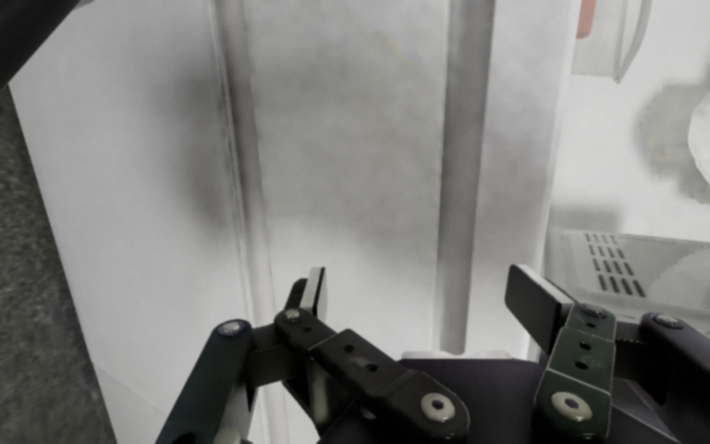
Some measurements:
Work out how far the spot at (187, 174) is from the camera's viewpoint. approximately 33.6 centimetres
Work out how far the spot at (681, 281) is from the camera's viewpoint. approximately 33.7 centimetres
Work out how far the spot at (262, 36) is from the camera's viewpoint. approximately 24.0 centimetres
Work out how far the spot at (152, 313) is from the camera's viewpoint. approximately 46.3 centimetres
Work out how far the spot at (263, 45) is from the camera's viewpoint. approximately 24.1 centimetres
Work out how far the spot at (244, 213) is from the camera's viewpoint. approximately 33.3 centimetres
